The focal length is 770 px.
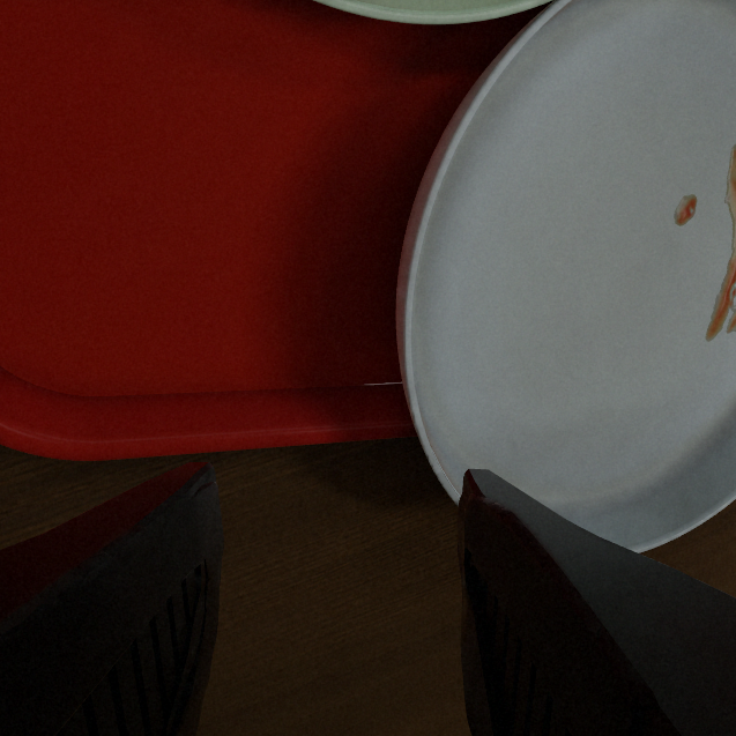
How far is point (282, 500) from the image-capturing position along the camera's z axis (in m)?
0.25

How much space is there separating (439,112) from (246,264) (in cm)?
6.4

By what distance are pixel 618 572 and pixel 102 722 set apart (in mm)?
45

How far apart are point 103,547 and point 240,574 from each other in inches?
7.78

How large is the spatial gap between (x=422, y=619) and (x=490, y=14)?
0.23 meters

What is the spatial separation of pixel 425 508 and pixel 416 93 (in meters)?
0.15

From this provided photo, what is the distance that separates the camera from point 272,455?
23.8cm

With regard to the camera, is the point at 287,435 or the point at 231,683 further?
the point at 231,683

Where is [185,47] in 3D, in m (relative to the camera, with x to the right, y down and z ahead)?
(-0.040, -0.070, 0.168)

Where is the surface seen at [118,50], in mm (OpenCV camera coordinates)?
(-53, -68, 163)

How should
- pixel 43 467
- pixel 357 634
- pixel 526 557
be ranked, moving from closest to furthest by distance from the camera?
pixel 526 557 → pixel 43 467 → pixel 357 634

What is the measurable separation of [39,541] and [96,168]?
0.410 feet

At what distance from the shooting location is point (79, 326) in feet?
0.61

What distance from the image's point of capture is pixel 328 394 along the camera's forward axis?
224 mm

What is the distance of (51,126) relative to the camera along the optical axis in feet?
0.54

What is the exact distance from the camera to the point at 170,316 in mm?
196

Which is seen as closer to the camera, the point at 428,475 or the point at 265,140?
the point at 265,140

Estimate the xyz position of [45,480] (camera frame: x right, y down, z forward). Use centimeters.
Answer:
(-8.8, 3.1, 21.0)

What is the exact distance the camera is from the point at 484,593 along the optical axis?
8.9 centimetres

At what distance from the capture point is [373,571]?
0.28m

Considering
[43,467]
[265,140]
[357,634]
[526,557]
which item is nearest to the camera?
[526,557]

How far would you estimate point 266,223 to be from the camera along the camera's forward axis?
0.20 m

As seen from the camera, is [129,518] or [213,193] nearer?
[129,518]
